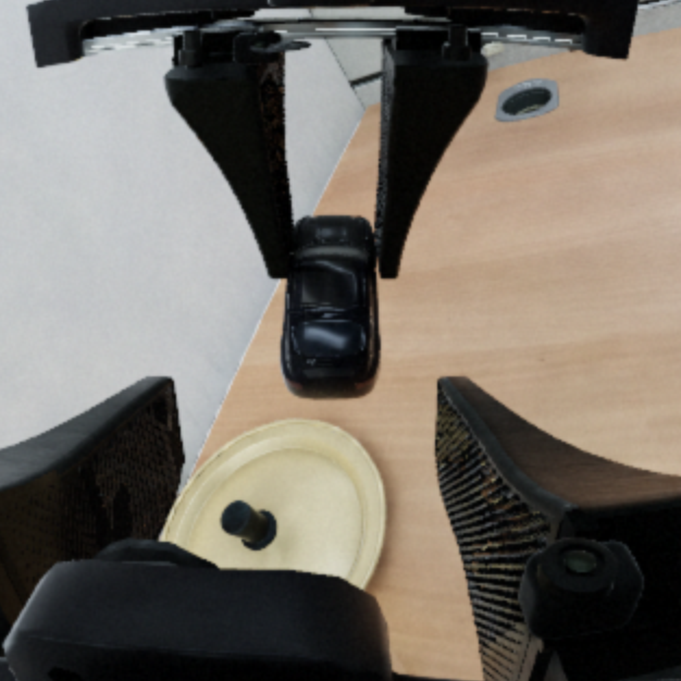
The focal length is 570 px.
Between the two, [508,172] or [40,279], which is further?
[508,172]

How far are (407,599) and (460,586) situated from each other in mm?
29

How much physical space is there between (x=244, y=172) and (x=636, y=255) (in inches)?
11.53

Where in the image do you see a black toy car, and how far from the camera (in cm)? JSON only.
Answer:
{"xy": [318, 312], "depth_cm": 14.9}

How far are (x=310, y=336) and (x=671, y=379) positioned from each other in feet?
0.744

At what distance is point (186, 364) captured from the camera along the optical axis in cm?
42.2

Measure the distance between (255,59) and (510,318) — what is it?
0.283 m

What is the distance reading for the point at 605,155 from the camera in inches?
16.12

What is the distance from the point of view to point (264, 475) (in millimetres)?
367

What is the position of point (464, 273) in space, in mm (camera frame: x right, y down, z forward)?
(91, -49, 408)

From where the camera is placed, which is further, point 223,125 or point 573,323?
point 573,323

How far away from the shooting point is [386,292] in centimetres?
43.7

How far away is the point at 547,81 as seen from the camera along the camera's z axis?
521mm

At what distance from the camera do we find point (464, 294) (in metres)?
0.394

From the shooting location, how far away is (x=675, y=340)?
0.933 feet

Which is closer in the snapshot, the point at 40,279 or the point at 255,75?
the point at 255,75

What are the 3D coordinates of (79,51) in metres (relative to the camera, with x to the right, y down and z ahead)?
(-0.073, -0.077, 0.129)

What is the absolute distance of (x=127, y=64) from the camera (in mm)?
375
